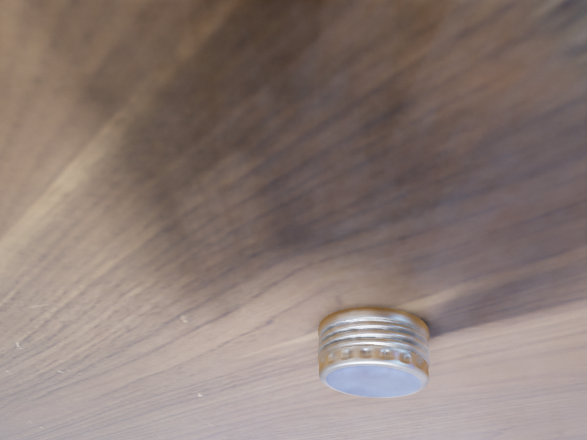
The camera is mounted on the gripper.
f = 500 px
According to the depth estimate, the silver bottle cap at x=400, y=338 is 16.3 centimeters from the camera.
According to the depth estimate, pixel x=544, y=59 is 8.6 centimeters from the camera.
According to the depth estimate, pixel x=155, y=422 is 33.7 centimeters from the camera.
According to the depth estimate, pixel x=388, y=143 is 10.5 centimeters from the camera.
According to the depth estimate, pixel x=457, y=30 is 8.3 centimeters from the camera.
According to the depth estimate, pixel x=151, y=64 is 9.4 centimeters from the camera.
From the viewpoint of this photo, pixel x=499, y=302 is 15.7 centimeters away.
